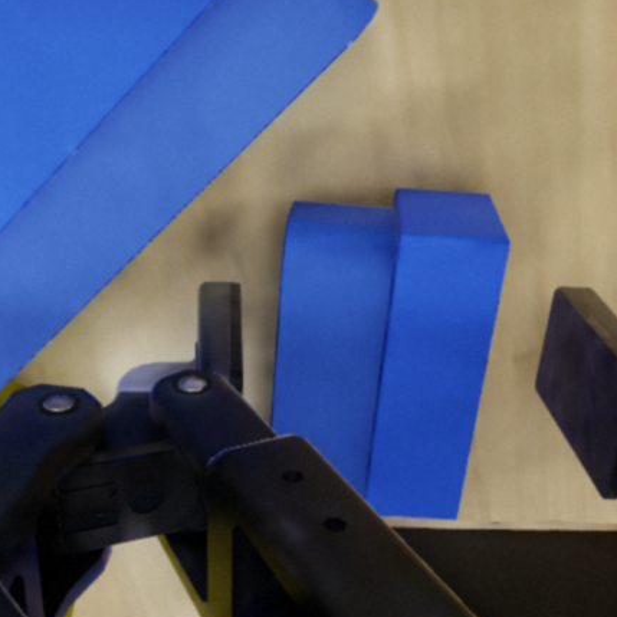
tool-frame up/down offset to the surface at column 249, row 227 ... 1.2 centimetres up.
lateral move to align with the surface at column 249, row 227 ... 2.8 centimetres left.
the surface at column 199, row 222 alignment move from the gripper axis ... 3.8 centimetres left, then 1.3 centimetres up.
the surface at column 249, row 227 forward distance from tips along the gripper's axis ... 2.3 centimetres.
